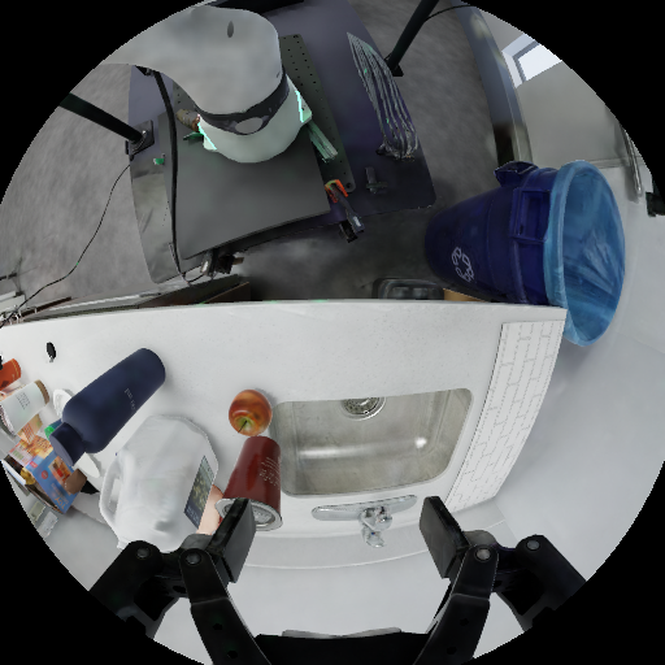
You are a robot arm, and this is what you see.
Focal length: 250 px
How much farther forward along the approach axis is the white plastic jug at (x=179, y=474) than the fingertips in cm? -> about 15.8cm
In gripper-forward terms, how far away is the dark blue bottle at (x=91, y=404) from the tips in cm? -> about 6.9cm
Tell me the gap between the fingertips and the tumbler at (x=244, y=477). (in cm) -> about 24.6cm
Tell me whether the jaws would still fall short of the red apple at (x=252, y=421) once pushed 10cm along their axis. Reply YES or NO. -> YES
Relative to the hand, does the spot at pixel (x=129, y=489) fall on the left or right? -> left
How big a vertical shift, in the gripper's own frame, aims the gripper at the dark blue bottle at (x=91, y=404) in cm? -> up by 0.4cm
Along the gripper's axis, how far is the spot at pixel (x=129, y=489) ahead of the jaws in cm? -> about 8.9cm
